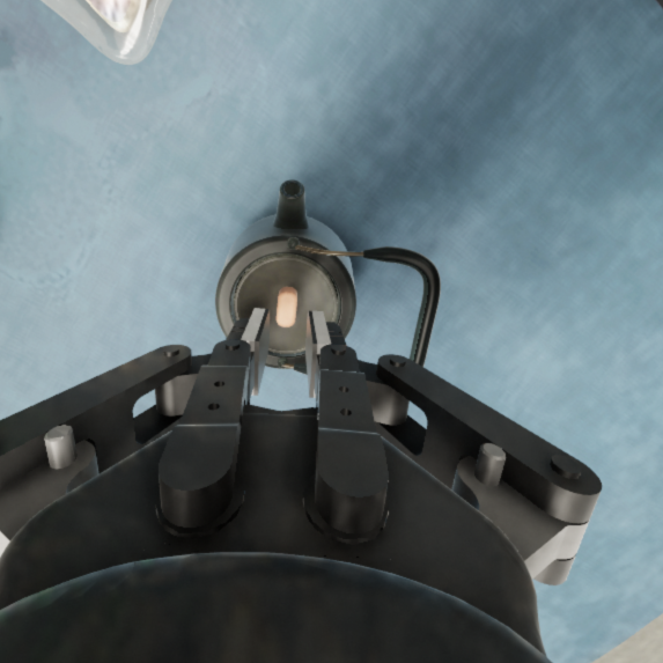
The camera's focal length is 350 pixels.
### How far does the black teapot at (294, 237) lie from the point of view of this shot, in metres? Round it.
Approximately 0.17 m.

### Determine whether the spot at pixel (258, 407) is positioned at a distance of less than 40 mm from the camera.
No.

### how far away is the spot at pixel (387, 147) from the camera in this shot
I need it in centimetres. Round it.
Approximately 22 cm.

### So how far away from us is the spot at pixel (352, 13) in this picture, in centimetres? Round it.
Approximately 19 cm.

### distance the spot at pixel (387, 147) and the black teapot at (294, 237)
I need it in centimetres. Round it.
Approximately 10 cm.

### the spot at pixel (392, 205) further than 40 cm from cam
No.

